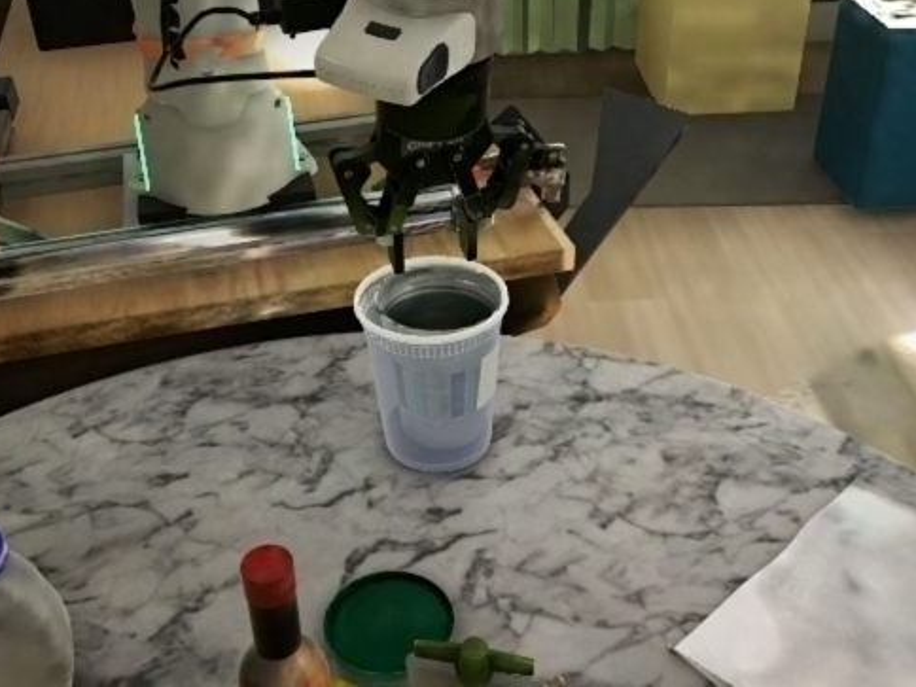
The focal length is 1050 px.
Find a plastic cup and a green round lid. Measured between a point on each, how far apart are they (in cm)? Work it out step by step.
Plastic cup: pixel (415, 379), depth ≈ 77.1 cm
Green round lid: pixel (392, 608), depth ≈ 71.0 cm
Offset in the image plane ≈ 15.2 cm
Depth offset = 77.1 − 71.0 = 6.1 cm
Total distance = √(offset in the image plane² + depth offset²) = √(15.2² + 6.1²) = 16.4 cm
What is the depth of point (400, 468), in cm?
83.5
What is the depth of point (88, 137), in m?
1.290
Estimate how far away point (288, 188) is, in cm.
102.7
